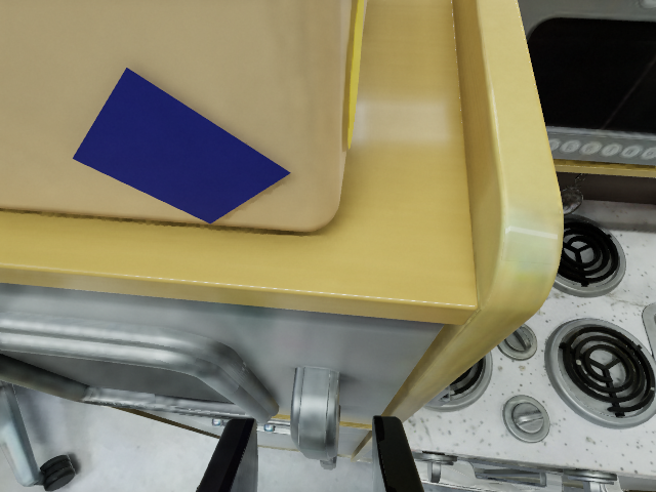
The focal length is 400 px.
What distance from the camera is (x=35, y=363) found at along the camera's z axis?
223mm

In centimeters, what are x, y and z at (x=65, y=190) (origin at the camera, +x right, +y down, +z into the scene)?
(-5.7, -1.2, 8.7)

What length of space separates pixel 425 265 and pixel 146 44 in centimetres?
6.9

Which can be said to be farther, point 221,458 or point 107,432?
point 107,432

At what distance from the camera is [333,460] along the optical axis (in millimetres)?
436

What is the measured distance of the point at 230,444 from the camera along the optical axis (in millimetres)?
82

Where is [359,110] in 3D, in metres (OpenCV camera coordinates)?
(0.009, -0.040, 0.119)

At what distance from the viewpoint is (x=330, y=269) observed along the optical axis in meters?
0.093

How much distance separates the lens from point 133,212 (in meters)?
0.092

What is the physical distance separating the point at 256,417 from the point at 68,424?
104.5 centimetres

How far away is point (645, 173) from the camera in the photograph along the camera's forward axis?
0.358 metres

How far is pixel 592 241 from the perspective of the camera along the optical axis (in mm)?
579

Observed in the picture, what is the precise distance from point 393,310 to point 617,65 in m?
0.305

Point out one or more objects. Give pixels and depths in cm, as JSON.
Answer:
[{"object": "hob knob", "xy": [532, 423], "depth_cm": 46.7}]

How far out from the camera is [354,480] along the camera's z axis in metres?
0.942

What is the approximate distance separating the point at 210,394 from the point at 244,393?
78 millimetres

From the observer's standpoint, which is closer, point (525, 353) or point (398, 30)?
point (398, 30)

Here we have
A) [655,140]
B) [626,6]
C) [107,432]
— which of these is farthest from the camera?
[107,432]
